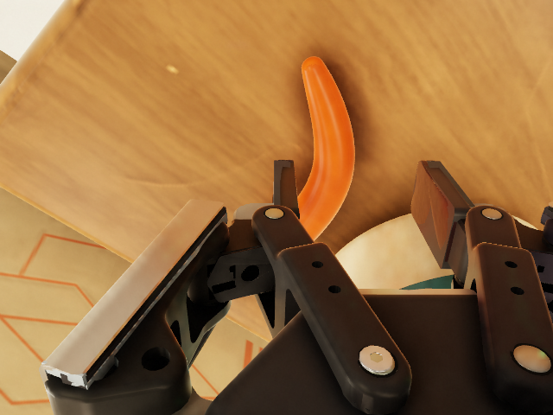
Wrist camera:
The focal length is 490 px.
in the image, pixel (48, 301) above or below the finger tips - below
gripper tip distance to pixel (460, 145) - 4.7 centimeters
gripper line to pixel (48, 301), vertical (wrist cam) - down 7.5 centimeters
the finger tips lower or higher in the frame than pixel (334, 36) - lower
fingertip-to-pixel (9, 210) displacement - left 15.9 centimeters; down 4.2 centimeters; forward 5.3 centimeters
